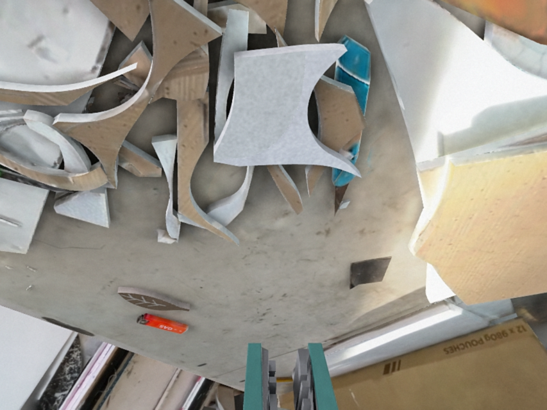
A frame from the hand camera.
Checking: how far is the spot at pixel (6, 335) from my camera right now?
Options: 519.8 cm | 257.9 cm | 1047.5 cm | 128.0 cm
128.0 cm

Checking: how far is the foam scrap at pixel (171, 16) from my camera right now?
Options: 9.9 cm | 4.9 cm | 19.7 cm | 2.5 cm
19.7 cm

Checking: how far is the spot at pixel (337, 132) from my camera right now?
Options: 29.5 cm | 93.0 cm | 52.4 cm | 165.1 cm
29.5 cm

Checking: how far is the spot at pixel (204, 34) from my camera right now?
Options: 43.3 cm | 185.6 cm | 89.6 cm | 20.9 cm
20.9 cm

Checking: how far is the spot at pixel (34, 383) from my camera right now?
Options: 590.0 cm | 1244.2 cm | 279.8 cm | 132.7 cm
132.7 cm

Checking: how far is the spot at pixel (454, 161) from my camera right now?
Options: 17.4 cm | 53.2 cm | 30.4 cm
30.4 cm

